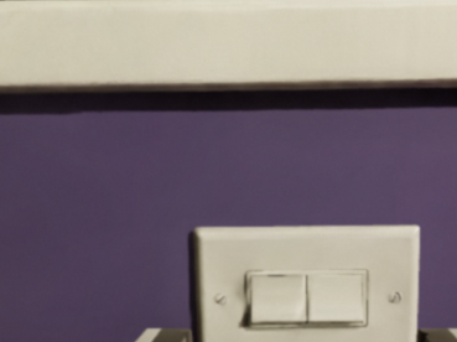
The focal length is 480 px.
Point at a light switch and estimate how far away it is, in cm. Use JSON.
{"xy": [216, 250], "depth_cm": 26.6}
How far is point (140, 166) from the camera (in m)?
0.266
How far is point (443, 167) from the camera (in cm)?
26.5
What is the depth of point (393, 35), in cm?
23.7
